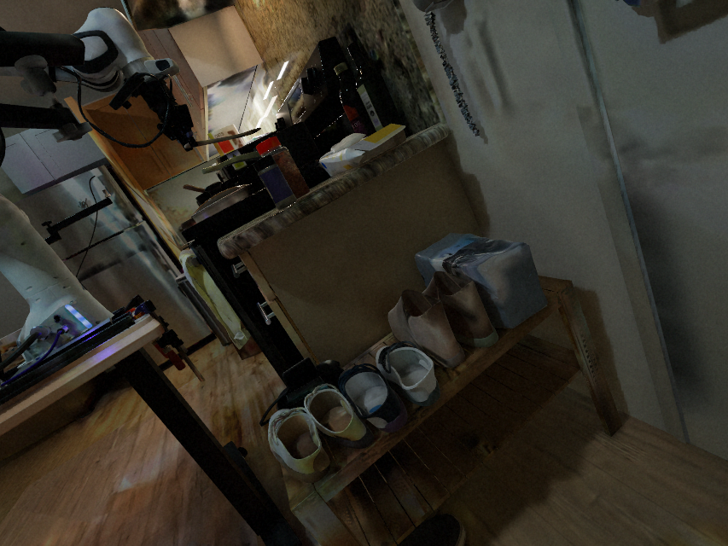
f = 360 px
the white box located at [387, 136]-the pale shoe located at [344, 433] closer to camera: The pale shoe
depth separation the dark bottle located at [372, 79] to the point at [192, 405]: 51.6 in
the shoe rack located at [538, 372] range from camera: 35.2 in
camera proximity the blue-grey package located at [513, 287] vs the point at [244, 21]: The blue-grey package located at [513, 287]
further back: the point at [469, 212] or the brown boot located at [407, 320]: The point at [469, 212]
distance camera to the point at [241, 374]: 91.4 in
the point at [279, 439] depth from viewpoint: 26.2 in
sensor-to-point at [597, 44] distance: 20.8 in
